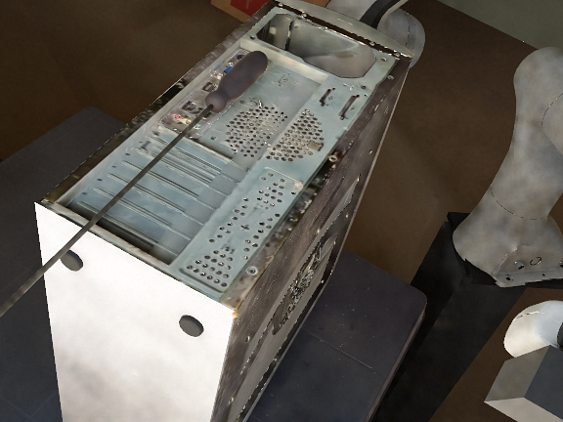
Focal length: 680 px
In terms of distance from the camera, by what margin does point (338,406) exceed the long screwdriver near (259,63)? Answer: 28.6 centimeters
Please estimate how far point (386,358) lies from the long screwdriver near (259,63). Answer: 56.5 centimeters
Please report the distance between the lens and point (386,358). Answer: 107.7 centimeters
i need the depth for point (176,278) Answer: 52.3 centimeters
